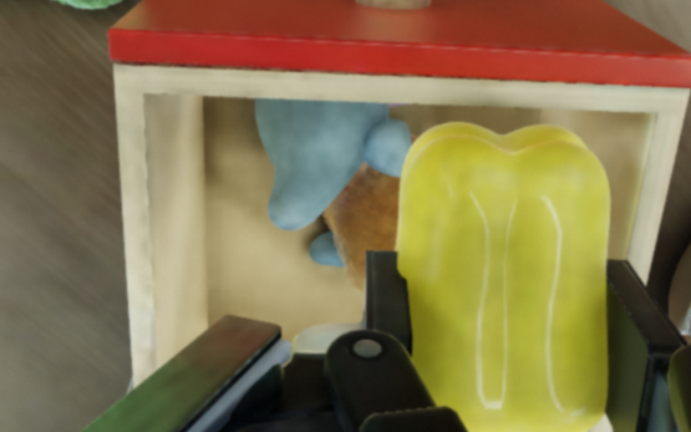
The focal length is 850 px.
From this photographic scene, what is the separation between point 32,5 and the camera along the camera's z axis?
250mm

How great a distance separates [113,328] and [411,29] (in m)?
0.18

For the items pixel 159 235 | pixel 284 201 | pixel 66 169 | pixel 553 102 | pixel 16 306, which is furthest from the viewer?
pixel 16 306

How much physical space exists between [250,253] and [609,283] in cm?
14.3

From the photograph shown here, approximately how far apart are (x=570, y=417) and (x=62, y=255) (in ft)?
0.65

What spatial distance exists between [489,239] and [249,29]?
64 millimetres

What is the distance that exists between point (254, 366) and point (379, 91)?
7.1 centimetres

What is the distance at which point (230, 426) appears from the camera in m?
0.11

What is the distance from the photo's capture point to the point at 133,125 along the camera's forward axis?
0.17m

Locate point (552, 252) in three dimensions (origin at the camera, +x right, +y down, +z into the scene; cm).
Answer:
(3.5, 0.6, 14.4)

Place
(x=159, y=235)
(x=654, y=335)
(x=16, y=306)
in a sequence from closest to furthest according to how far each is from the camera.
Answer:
(x=654, y=335) → (x=159, y=235) → (x=16, y=306)

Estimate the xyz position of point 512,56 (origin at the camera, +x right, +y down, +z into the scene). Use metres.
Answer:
(0.032, -0.031, 0.164)

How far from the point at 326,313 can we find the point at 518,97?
13.4 cm

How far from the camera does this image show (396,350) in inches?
4.84

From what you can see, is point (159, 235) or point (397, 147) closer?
point (159, 235)

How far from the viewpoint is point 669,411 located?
0.419 feet

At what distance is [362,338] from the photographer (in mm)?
126

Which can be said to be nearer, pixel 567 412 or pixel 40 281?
pixel 567 412

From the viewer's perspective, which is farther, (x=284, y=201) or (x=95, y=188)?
(x=95, y=188)

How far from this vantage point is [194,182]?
24.1 cm

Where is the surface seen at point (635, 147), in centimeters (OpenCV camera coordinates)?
(6.2, -1.5, 18.1)

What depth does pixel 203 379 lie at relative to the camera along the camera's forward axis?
0.353 ft

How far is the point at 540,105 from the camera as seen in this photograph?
168 millimetres
